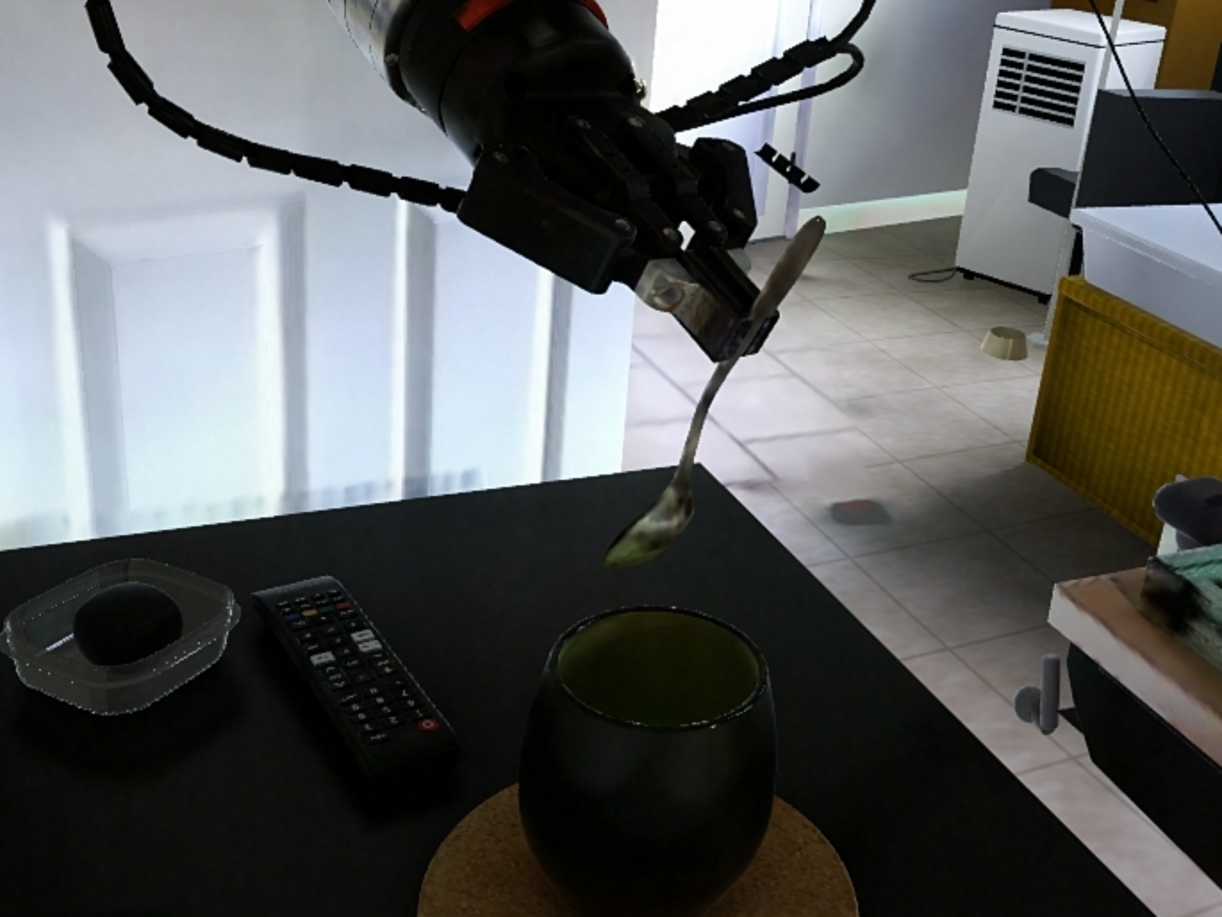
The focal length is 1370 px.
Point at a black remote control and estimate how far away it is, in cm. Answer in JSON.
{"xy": [398, 725], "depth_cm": 64.6}
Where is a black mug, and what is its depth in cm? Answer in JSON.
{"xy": [659, 776], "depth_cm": 51.1}
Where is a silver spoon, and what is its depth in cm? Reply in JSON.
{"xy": [650, 534], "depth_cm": 52.0}
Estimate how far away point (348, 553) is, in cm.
82.3
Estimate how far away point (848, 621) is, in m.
0.82
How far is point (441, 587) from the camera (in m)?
0.80
